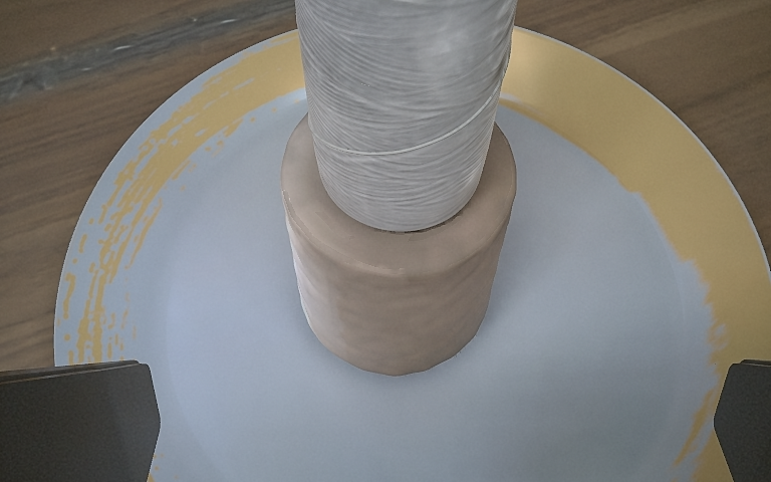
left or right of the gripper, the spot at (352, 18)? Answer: Left, no doubt.
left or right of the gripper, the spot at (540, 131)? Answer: Right, no doubt.
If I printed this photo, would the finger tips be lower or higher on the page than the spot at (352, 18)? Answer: The finger tips are lower in the photo.
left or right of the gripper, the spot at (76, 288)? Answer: Left, no doubt.
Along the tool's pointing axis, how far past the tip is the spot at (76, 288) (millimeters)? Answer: About 176 mm, forward only.
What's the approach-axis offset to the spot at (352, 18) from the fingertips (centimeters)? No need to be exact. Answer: About 9 cm, forward only.
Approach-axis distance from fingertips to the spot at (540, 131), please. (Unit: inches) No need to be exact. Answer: Looks like 10 in.
